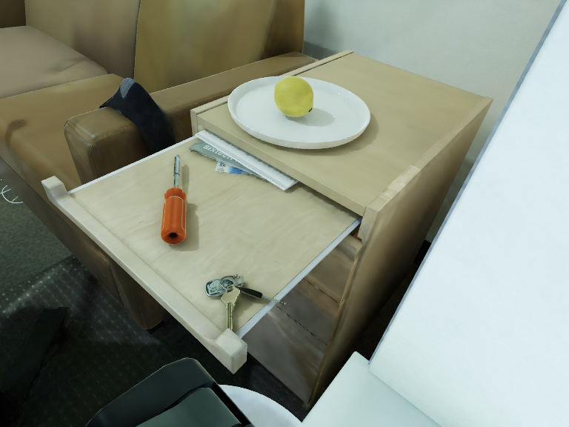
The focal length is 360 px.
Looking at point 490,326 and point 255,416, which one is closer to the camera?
point 255,416

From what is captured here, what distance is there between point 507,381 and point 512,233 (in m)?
0.098

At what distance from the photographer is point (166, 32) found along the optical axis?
3.957 ft

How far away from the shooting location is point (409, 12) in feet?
3.364

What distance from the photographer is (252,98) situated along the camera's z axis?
27.99 inches

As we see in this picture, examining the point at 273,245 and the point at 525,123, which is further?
the point at 273,245

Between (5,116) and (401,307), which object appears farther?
(5,116)

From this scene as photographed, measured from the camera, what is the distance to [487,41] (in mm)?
940

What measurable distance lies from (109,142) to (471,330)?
649 mm

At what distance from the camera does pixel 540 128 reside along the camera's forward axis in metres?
0.137

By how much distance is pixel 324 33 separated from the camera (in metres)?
1.223

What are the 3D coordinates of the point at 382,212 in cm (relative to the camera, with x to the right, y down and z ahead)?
(13.9, -0.2, 51.5)

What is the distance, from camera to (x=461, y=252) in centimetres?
18.3

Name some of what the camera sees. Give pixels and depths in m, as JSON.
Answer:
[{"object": "keys", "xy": [230, 299], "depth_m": 0.406}, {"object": "dark grey sock", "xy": [130, 105], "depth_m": 0.691}, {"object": "yellow lemon", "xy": [296, 101], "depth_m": 0.626}, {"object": "orange screwdriver", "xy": [170, 206], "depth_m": 0.480}]

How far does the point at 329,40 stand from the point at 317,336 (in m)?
0.971

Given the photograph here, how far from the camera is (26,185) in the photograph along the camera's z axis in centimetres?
120.3

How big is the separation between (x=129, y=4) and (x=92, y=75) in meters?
0.319

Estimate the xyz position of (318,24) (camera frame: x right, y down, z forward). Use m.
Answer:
(0.116, -0.635, 1.220)
